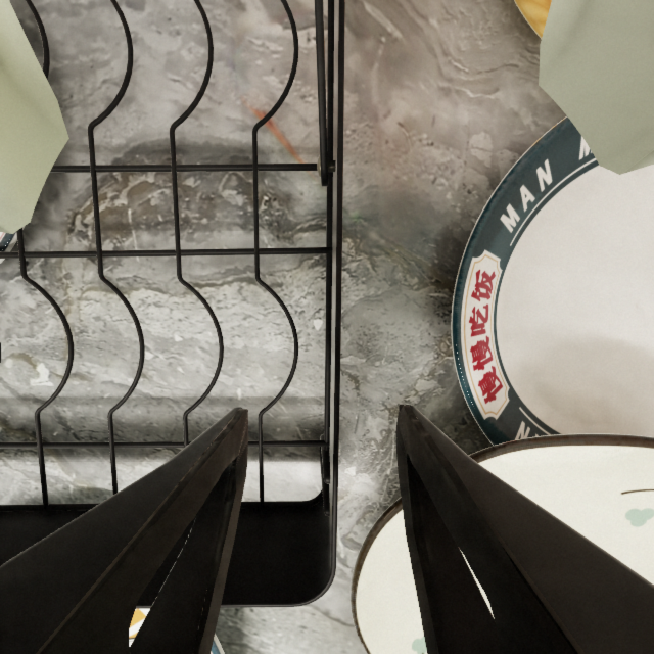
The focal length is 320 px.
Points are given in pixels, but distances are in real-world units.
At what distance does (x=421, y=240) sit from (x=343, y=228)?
0.041 metres

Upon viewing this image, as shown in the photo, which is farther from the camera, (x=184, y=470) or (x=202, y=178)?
(x=202, y=178)

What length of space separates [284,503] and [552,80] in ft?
0.579

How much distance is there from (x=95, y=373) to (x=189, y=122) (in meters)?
0.142

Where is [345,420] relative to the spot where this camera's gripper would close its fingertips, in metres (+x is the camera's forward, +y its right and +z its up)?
(0.076, 0.012, -0.022)

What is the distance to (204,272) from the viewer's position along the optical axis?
0.552 feet

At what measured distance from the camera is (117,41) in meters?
0.155

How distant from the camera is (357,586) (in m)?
0.153

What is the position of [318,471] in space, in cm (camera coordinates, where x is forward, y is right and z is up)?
(18.1, -0.5, -8.2)

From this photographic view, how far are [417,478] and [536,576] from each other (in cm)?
5.1

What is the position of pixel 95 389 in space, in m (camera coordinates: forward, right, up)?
(0.176, -0.128, -0.035)

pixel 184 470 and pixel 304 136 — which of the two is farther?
pixel 304 136

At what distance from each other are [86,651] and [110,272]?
0.565 feet

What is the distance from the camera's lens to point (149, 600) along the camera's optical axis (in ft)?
0.365

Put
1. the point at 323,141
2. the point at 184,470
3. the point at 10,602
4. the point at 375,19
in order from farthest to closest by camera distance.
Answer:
the point at 375,19 > the point at 323,141 > the point at 184,470 > the point at 10,602

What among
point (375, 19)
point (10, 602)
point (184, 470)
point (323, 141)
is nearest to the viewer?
point (10, 602)

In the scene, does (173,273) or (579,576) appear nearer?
(579,576)

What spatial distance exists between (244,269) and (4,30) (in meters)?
0.161

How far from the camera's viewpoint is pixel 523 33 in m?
0.154

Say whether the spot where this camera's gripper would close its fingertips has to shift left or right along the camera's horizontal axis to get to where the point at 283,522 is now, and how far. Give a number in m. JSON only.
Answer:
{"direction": "left", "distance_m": 0.019}

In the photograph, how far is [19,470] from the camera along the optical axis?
18.2cm

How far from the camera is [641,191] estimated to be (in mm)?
151

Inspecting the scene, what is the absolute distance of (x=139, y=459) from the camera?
0.593 feet

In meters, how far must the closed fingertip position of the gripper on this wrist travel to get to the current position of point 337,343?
0.026

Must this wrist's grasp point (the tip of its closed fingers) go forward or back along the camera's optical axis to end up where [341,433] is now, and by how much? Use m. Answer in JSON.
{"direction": "forward", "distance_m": 0.077}

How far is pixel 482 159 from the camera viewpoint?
16.1 cm

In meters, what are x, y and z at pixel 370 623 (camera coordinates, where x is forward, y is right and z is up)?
(0.169, 0.023, -0.157)
